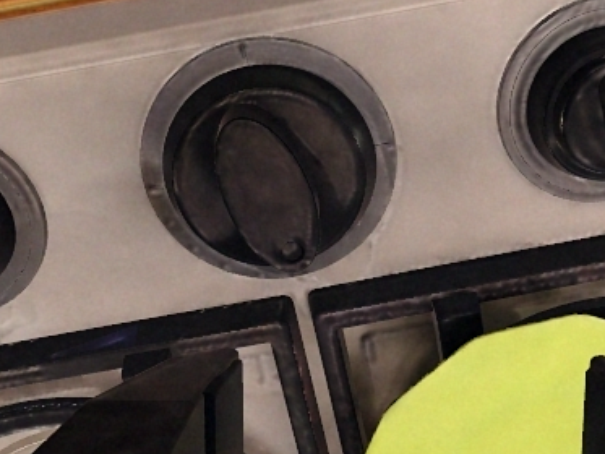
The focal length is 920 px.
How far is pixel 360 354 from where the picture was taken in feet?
0.784

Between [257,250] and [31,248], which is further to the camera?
[31,248]

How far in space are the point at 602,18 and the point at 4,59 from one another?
0.433 feet

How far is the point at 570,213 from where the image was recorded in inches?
8.75

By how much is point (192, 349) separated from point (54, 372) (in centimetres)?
3.4

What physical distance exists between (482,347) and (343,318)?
0.119 feet

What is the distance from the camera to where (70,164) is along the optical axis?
0.712ft

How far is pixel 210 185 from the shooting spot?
20.7 cm

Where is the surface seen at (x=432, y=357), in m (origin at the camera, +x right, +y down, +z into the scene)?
(0.034, 0.034, 0.239)

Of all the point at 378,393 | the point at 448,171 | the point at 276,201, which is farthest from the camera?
the point at 378,393

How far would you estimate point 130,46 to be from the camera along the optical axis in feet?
0.675

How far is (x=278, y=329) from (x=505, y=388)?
0.183ft

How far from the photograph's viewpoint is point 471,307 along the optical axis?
21.3 centimetres

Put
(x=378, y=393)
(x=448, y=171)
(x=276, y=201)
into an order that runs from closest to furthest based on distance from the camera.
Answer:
1. (x=276, y=201)
2. (x=448, y=171)
3. (x=378, y=393)

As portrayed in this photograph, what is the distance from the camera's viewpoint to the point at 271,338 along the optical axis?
0.732 feet

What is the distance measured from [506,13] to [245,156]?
66 mm

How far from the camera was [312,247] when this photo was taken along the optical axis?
7.95 inches

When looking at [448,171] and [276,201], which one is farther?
[448,171]

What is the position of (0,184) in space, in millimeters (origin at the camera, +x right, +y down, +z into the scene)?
(-69, -10, 216)

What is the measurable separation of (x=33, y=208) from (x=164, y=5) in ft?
0.185

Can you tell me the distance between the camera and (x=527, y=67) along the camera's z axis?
20.5cm

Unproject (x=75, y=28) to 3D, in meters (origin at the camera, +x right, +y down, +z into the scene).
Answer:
(-0.050, -0.044, 0.207)

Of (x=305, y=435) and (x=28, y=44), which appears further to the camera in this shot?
(x=305, y=435)
